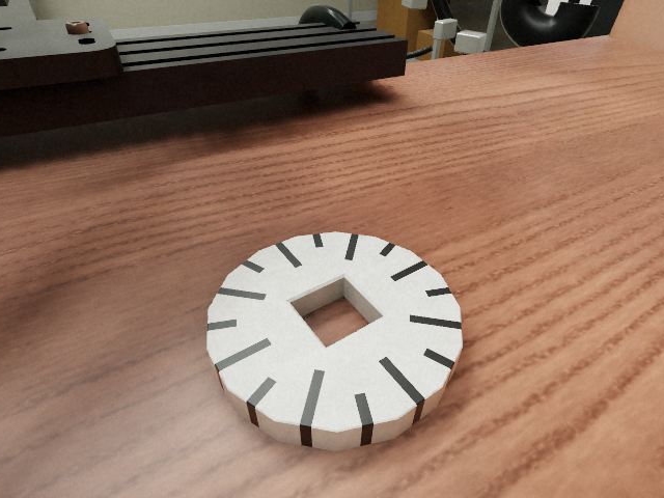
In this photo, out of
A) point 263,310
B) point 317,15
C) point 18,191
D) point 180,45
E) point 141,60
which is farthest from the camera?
point 317,15

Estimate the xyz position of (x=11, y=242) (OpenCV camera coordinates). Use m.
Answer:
(-0.106, -0.002, 0.141)

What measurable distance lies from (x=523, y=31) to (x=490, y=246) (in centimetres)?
94.6

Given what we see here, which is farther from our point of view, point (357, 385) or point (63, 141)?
point (63, 141)

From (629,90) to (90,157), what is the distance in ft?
1.080

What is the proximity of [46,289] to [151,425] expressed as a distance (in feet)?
0.200

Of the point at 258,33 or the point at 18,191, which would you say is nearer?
the point at 18,191

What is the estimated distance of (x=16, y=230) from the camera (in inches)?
5.76

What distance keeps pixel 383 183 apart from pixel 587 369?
10.2 centimetres

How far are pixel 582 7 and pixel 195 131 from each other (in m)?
0.926

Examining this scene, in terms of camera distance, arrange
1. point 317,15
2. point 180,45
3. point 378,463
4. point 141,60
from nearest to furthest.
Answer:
point 378,463
point 141,60
point 180,45
point 317,15

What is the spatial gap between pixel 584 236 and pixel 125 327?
154mm

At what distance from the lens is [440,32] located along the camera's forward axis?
0.573 m

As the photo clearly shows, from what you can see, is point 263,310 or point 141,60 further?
point 141,60

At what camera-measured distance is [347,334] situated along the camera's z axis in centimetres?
11.1

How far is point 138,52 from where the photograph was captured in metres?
0.201

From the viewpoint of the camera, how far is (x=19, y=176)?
17.5 cm

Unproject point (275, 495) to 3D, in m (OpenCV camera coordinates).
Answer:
(-0.011, 0.048, 0.080)

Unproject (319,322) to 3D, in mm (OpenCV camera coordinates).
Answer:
(-3, 20, 114)

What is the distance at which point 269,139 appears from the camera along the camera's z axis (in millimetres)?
204

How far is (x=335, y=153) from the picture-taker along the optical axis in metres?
0.194

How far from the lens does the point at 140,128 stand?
21.3 cm

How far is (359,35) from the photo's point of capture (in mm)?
232
